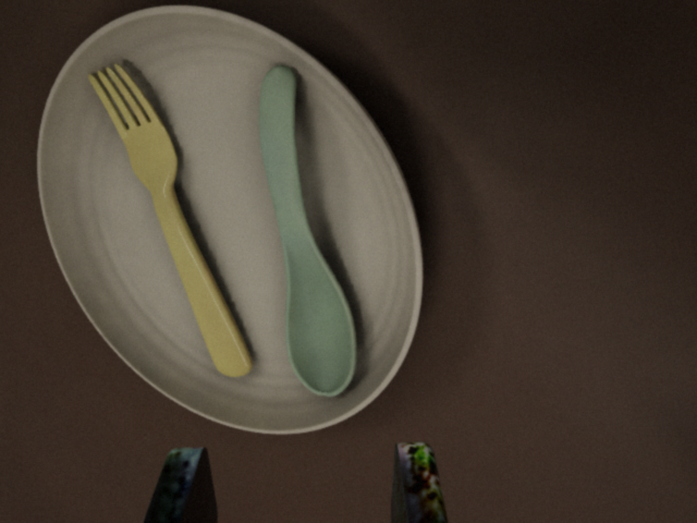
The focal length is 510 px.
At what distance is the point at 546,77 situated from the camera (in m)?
0.178

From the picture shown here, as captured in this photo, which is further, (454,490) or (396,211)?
(454,490)

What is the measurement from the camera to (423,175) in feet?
0.682

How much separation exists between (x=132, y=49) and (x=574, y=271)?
20.3 cm

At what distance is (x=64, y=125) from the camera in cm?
24.2

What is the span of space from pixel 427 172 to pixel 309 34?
0.072 meters

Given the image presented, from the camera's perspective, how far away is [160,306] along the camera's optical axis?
0.286m

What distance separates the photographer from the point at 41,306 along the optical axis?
34.2 centimetres

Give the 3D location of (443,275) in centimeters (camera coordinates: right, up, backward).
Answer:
(4.1, -0.6, -22.1)

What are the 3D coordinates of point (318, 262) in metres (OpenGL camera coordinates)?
(-0.013, 0.000, -0.222)

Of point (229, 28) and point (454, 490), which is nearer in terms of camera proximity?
point (229, 28)

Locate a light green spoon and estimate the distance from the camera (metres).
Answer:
(319,371), 0.248 metres

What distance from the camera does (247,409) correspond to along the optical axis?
0.889 ft

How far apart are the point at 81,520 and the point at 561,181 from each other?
0.468 m

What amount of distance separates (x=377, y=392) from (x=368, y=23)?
0.148 meters

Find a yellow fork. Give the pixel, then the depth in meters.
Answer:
[215,319], 0.261 meters

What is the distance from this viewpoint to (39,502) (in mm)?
456

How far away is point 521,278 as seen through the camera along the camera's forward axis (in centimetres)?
20.9

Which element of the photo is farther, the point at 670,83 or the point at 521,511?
the point at 521,511
